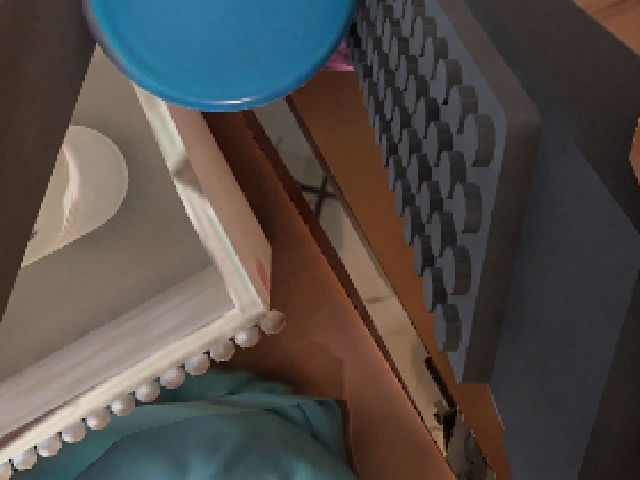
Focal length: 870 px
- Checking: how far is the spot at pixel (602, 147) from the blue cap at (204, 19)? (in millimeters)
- 60 mm
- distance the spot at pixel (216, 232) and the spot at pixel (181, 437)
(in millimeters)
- 86 mm
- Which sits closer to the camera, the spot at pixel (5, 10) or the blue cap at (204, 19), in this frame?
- the spot at pixel (5, 10)
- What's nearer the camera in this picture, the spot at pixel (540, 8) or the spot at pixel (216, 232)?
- the spot at pixel (540, 8)
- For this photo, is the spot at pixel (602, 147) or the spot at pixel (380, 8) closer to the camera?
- the spot at pixel (602, 147)
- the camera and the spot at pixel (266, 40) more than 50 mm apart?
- yes
